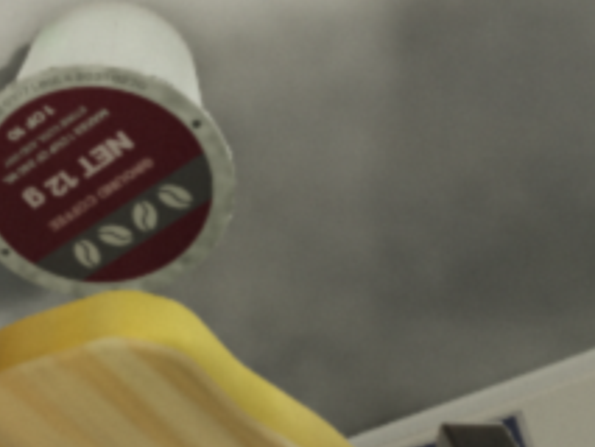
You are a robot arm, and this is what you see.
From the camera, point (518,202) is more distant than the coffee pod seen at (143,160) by 0.07 m.
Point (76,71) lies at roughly 0.17 m from the camera.
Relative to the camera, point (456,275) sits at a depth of 0.26 m.
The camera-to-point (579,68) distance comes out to 0.23 m.
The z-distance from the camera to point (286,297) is 0.26 m.
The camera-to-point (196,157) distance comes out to 0.18 m.
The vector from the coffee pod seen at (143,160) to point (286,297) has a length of 0.09 m.
